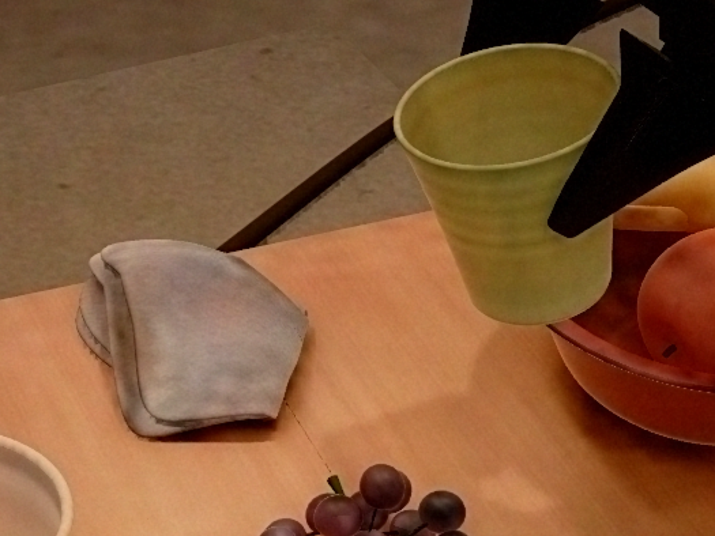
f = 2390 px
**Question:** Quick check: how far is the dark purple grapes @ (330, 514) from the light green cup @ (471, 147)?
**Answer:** 0.140 meters

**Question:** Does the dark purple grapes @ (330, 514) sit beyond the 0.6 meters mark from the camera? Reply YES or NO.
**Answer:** YES

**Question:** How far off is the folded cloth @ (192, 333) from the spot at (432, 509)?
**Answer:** 0.140 meters

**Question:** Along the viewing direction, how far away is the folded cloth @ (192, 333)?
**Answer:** 0.950 meters

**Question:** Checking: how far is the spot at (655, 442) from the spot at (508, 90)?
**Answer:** 0.171 meters

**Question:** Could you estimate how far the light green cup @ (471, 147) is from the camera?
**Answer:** 0.854 meters

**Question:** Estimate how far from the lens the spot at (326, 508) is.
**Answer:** 0.841 meters

